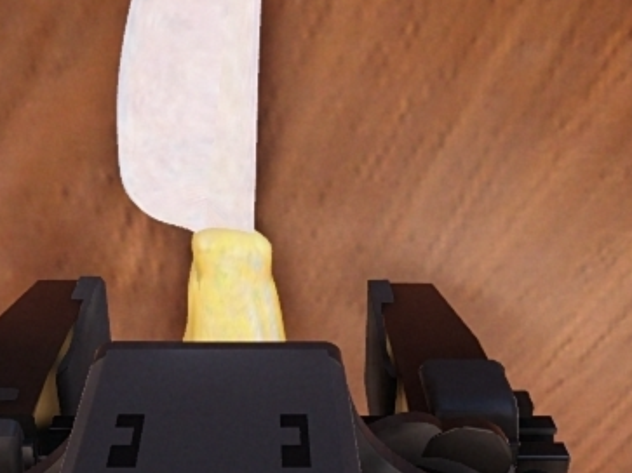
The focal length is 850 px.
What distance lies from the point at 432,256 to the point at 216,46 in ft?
0.203

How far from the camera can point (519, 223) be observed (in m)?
0.174

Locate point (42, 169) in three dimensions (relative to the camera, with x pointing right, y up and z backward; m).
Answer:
(-0.054, 0.013, -0.164)

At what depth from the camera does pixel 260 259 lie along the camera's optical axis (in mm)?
166

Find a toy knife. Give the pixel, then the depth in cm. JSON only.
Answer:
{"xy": [195, 143], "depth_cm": 15.8}

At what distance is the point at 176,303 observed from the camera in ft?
0.586

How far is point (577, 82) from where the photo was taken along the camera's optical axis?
0.162 m

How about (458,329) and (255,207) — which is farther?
(255,207)

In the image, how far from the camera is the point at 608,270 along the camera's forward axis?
18.0 cm

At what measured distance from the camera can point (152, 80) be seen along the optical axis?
15.3 cm

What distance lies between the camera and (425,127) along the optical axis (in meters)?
0.164

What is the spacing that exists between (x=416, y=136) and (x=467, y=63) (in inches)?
0.64

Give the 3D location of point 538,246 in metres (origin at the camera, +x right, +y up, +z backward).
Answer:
(0.045, -0.002, -0.177)

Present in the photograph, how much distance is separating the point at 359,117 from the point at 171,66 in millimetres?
37

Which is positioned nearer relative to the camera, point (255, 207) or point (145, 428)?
point (145, 428)

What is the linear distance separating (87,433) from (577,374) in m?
0.138

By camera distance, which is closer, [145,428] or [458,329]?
[145,428]

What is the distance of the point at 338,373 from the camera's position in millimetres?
91
